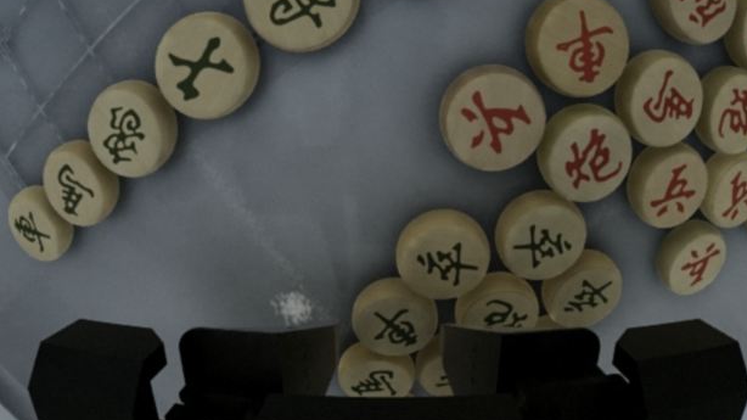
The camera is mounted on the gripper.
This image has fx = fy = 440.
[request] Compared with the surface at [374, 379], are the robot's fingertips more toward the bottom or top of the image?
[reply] top
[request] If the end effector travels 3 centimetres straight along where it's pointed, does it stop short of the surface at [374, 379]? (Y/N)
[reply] N
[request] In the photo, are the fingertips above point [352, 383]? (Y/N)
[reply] Y
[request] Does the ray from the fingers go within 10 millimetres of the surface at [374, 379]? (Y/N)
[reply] N
